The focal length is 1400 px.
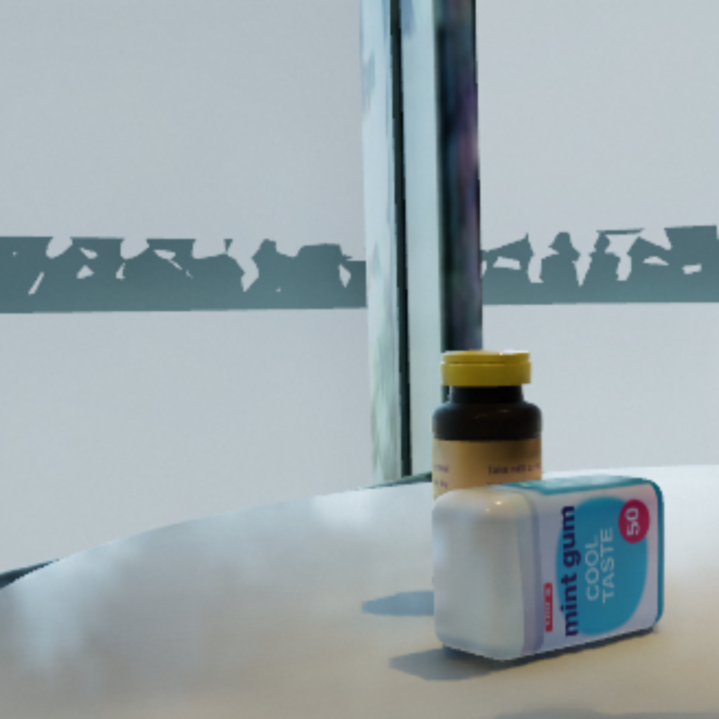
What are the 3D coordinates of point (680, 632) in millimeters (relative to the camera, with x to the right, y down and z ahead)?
(125, 107, 544)

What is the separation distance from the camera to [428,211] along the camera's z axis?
6.511 feet

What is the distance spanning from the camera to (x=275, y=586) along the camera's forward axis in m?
0.657

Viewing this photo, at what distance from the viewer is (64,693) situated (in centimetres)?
48.6

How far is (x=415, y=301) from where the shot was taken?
2100 millimetres

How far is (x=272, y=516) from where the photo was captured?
87.5 cm

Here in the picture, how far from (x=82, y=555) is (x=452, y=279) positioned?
1.237 meters

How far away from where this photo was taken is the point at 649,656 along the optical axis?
0.509 meters

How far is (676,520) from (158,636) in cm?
36.6

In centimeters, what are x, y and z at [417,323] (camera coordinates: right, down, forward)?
(8.7, -5.4, 209.0)

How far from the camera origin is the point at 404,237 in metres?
2.150

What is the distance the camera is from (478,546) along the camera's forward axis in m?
0.497

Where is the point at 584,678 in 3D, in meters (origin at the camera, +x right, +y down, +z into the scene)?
(0.078, 0.110, 0.482)

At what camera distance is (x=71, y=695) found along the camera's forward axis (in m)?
0.483
